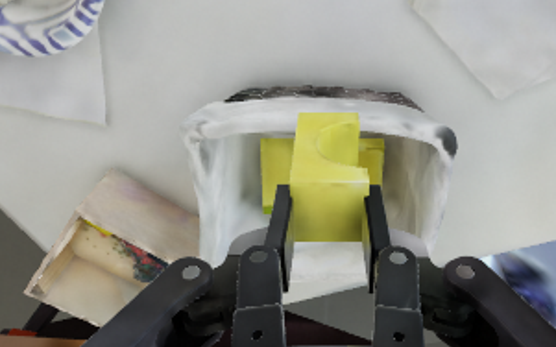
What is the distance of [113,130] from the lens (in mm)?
393

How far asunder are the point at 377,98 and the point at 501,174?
0.152 metres

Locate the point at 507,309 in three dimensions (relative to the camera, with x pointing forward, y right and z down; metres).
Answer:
(0.103, 0.060, 0.035)

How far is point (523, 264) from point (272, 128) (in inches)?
29.89

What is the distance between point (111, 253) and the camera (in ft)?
1.561

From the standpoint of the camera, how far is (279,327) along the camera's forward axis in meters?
0.101

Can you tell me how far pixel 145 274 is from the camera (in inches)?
18.85

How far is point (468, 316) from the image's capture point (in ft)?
0.400

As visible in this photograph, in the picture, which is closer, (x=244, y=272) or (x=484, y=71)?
(x=244, y=272)

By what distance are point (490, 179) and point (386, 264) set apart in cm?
29.9

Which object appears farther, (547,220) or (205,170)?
(547,220)

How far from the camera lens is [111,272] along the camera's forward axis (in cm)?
49.3

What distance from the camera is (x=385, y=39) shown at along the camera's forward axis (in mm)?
311

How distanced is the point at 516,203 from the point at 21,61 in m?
0.448

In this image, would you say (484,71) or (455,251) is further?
(455,251)

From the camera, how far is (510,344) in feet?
0.321

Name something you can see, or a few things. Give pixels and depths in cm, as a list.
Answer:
- wooden box (80, 251): 48.0 cm
- yellow block (322, 157): 16.7 cm

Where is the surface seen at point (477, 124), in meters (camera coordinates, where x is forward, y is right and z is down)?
(0.339, 0.172, -0.042)
